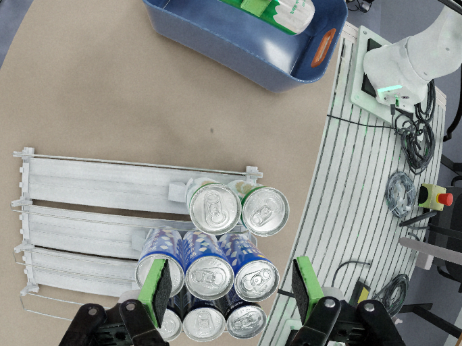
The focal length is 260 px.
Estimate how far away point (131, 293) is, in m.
0.119
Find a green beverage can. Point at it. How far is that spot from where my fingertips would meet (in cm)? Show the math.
Where the fingertips would meet: at (230, 262), depth ≈ 15.8 cm
Green beverage can: at (262, 213), depth ≈ 26.8 cm
Forward = object depth − fingertip depth = 26.8 − 15.8 = 11.0 cm
Right of the fingertips ≈ 3.1 cm
Down from the fingertips ≈ -1.9 cm
Distance = √(forward² + right² + down²) = √(11.0² + 3.1² + (-1.9)²) = 11.6 cm
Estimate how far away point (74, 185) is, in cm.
34.0
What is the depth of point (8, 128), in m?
0.313
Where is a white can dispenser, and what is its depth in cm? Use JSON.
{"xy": [103, 274], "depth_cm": 35.8}
